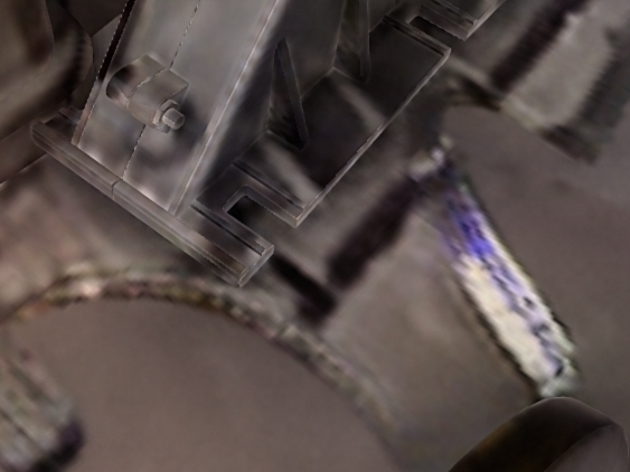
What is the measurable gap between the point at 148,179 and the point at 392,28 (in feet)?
0.309

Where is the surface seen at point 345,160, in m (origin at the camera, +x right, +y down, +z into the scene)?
(0.008, -0.021, 0.256)

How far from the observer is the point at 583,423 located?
4.41 inches

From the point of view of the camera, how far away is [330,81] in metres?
0.271

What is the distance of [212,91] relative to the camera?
226 mm

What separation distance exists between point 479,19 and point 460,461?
0.708 feet

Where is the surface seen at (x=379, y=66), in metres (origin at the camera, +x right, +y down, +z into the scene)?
(0.019, -0.051, 0.276)

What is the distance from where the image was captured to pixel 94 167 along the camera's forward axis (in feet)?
0.800

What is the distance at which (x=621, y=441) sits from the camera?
128mm

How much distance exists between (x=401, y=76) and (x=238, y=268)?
0.271ft

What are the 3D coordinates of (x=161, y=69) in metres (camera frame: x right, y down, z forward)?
(-0.038, -0.041, 0.229)

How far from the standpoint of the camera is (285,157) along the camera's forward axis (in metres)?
0.254

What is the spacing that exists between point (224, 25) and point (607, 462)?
5.41 inches

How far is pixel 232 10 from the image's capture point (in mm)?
218

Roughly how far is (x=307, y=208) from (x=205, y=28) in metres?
0.055

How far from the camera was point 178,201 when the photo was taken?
9.32 inches

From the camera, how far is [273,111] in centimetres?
24.9
